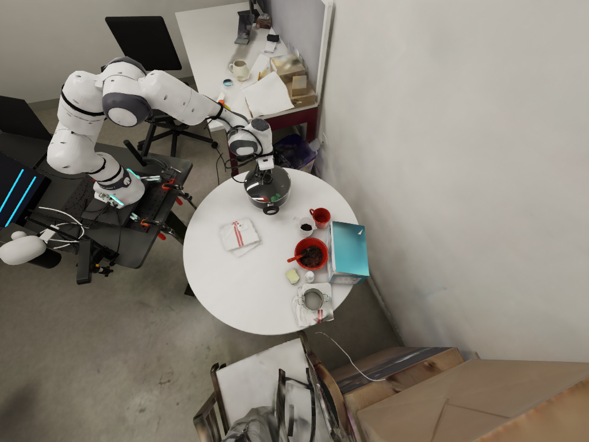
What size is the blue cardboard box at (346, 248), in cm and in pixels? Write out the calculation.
Physical size ≈ 28.7 cm
Opposite edges: (345, 222), (348, 284)
Size in pixels = √((348 − 345)² + (284 − 222)²) = 62 px
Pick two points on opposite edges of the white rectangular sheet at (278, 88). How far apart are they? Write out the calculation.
Physical size ≈ 26.8 cm
Opposite edges: (274, 70), (283, 111)
Size in pixels = √((283 − 274)² + (111 − 70)²) = 42 px
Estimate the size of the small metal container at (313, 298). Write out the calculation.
Physical size ≈ 9.9 cm
Opposite edges: (304, 307), (320, 292)
Size in pixels = √((320 − 304)² + (307 − 292)²) = 22 px
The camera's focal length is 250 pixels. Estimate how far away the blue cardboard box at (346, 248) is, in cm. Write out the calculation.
Depth = focal length × physical size / size in pixels = 250 × 28.7 / 62 = 115.7 cm
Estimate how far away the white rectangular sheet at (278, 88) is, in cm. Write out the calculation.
Depth = focal length × physical size / size in pixels = 250 × 26.8 / 42 = 159.5 cm
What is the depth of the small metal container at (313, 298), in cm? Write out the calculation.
Depth = focal length × physical size / size in pixels = 250 × 9.9 / 22 = 112.5 cm
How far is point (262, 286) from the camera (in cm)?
117.0
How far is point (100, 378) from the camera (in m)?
1.621
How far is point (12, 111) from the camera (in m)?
1.271
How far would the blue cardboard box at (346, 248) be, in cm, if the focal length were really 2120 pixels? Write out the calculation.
Depth = focal length × physical size / size in pixels = 2120 × 28.7 / 62 = 981.4 cm
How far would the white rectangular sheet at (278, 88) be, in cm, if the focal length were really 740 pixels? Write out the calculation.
Depth = focal length × physical size / size in pixels = 740 × 26.8 / 42 = 472.2 cm
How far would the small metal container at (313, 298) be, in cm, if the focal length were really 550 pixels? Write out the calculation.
Depth = focal length × physical size / size in pixels = 550 × 9.9 / 22 = 247.5 cm
